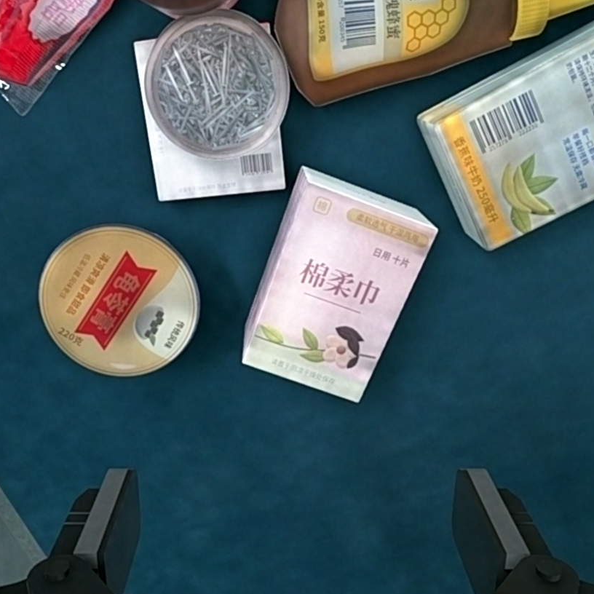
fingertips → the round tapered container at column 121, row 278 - 17.1 centimetres
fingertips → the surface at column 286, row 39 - 21.2 centimetres
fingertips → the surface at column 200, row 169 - 19.8 centimetres
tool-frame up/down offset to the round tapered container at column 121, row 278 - up: 1.6 centimetres
